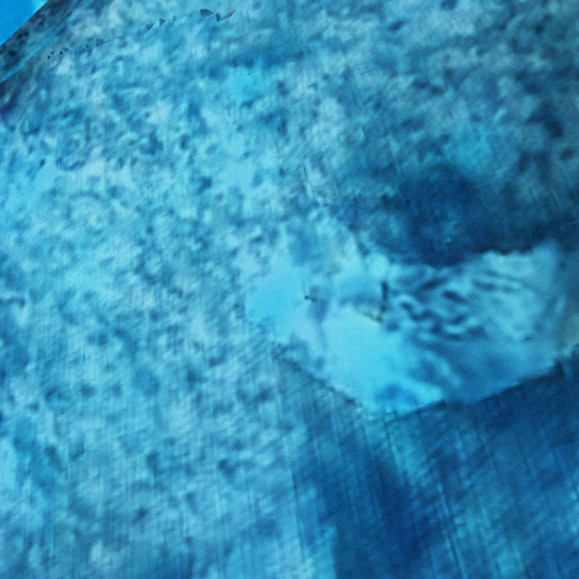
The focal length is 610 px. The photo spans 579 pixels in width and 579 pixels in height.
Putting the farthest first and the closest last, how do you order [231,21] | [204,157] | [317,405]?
1. [231,21]
2. [204,157]
3. [317,405]

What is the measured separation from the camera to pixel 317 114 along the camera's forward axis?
17.6 cm

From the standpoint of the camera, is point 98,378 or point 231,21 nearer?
point 98,378

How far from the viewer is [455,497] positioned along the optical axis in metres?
0.13

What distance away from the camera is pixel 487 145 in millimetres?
156

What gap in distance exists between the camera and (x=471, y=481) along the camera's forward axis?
0.13 meters

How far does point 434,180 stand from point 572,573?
0.295 feet

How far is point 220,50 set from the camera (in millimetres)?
201

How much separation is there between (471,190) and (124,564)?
12.1 centimetres

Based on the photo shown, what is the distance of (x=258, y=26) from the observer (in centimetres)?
20.0

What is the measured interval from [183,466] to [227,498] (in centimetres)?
1.4

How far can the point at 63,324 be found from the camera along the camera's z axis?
0.18 meters

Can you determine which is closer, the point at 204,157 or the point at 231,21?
the point at 204,157

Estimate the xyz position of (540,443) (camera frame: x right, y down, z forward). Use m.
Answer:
(0.051, 0.031, 0.128)

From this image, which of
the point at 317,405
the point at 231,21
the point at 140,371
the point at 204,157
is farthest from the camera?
the point at 231,21

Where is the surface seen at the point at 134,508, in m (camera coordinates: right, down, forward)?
(-0.037, 0.053, 0.147)

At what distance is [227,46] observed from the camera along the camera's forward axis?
0.20 m

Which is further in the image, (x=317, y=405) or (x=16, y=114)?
(x=16, y=114)

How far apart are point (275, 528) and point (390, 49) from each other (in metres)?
0.13

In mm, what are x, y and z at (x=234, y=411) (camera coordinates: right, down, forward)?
(-13, 29, 148)

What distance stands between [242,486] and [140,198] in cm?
9.3

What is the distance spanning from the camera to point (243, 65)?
19.5cm

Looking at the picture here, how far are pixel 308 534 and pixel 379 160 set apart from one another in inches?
3.68
